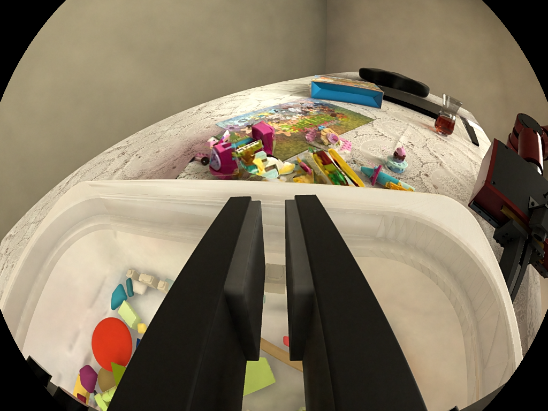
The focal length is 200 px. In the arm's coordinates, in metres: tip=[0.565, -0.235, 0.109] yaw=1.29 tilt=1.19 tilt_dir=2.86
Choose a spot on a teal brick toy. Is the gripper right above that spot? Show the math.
Teal brick toy: at (388, 181)
Spot straight below the gripper: (278, 313)
Error right in the picture ≈ 0.142 m
Error up in the picture ≈ 0.144 m
Picture right, in the arm's axes = (cos(yaw), sin(yaw)) = (cos(1.29), sin(1.29)) = (0.277, 0.961)
Picture up, in the arm's axes = (-sin(yaw), cos(yaw)) = (-0.961, 0.277)
Move = error right × picture right + error up × picture up = 0.142 × (0.277, 0.961) + 0.144 × (-0.961, 0.277) = (-0.099, 0.176) m
Goal = tip + move = (0.565, -0.235) + (-0.099, 0.176) = (0.466, -0.059) m
Length of the move = √((-0.099)² + 0.176²) = 0.202 m
Lined up (within 0.02 m)? 0.202 ≥ 0.02, so no
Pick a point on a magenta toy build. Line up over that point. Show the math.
Magenta toy build: at (229, 150)
Spot straight below the gripper: (278, 313)
Error right in the picture ≈ -0.052 m
Error up in the picture ≈ 0.160 m
Picture right, in the arm's axes = (cos(yaw), sin(yaw)) = (cos(1.29), sin(1.29)) = (0.277, 0.961)
Picture up, in the arm's axes = (-sin(yaw), cos(yaw)) = (-0.961, 0.277)
Move = error right × picture right + error up × picture up = -0.052 × (0.277, 0.961) + 0.160 × (-0.961, 0.277) = (-0.168, -0.006) m
Goal = tip + move = (0.565, -0.235) + (-0.168, -0.006) = (0.397, -0.241) m
Length of the move = √((-0.168)² + (-0.006)²) = 0.168 m
Already lined up (within 0.02 m)? 0.168 ≥ 0.02, so no
